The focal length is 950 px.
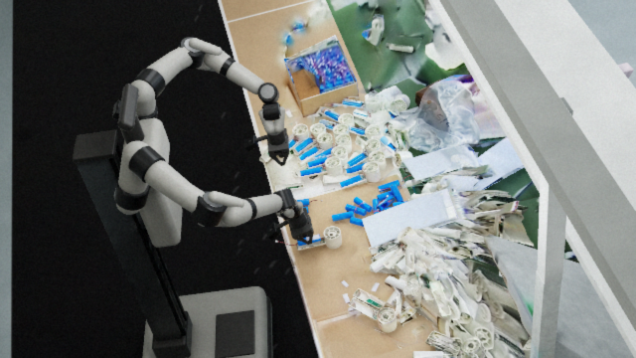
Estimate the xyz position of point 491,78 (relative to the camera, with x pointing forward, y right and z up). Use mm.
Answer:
(1667, 305, 177)

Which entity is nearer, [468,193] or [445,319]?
[445,319]

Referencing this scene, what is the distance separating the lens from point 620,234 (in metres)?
1.364

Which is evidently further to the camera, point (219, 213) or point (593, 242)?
point (219, 213)

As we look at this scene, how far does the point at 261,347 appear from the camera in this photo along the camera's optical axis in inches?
138.27

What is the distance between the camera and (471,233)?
2948mm

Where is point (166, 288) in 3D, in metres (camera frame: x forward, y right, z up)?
(3.282, -0.525, -0.380)

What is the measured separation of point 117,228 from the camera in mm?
3039

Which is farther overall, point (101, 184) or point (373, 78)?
point (373, 78)

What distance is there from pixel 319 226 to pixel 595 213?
1793mm

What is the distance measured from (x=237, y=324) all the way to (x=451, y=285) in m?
1.080

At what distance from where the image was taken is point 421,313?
2823 millimetres

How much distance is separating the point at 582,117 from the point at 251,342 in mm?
1691

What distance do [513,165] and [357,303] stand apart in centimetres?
75.9

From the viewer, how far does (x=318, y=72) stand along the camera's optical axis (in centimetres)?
360.0

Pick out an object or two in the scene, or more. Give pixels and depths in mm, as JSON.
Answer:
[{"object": "heap housing", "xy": [414, 290], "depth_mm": 2791}]

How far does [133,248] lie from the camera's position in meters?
3.110

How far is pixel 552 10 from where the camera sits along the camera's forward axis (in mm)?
2593
